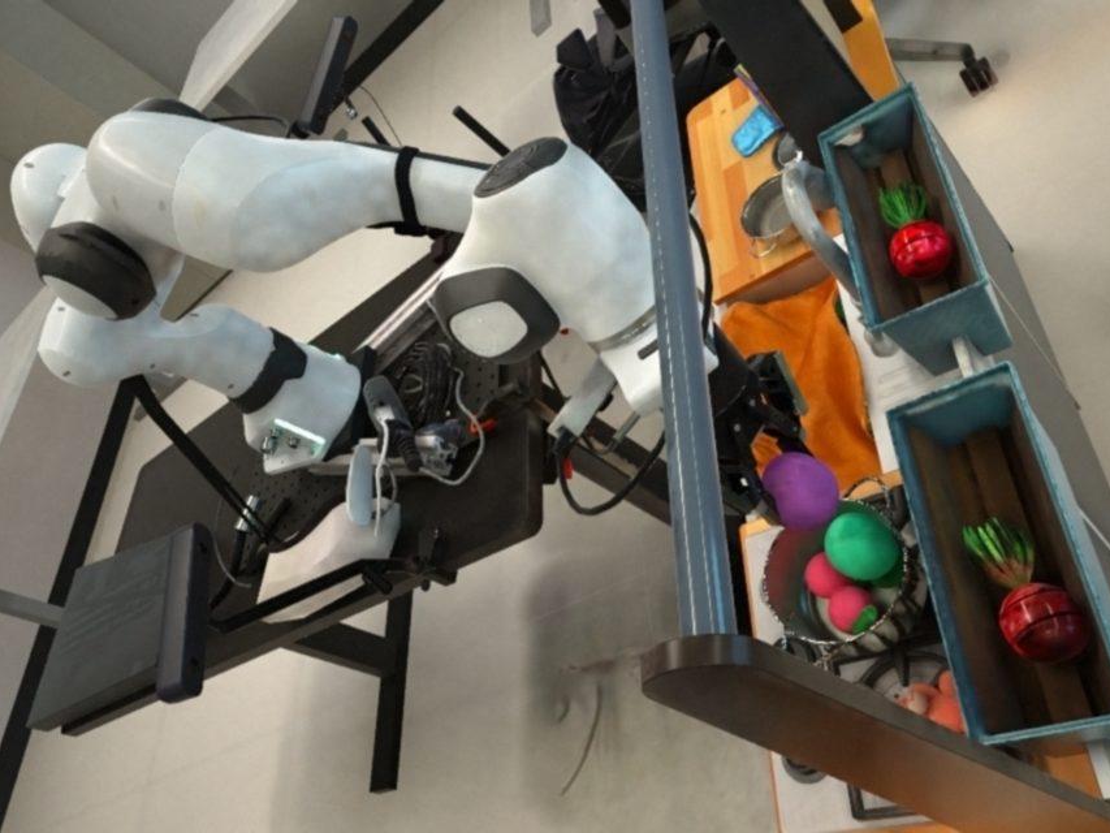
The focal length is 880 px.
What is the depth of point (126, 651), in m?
1.51
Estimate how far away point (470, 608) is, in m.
2.11
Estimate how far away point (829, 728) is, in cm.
36.3
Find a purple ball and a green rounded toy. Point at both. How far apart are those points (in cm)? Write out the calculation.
Purple ball: at (798, 474), depth ≈ 68.8 cm
Green rounded toy: at (847, 536), depth ≈ 74.8 cm
Difference across the image ≈ 8.3 cm
Depth difference = 74.8 - 68.8 = 6.0 cm
Distance = √(difference across the image² + depth difference²) = √(8.3² + 6.0²) = 10.2 cm
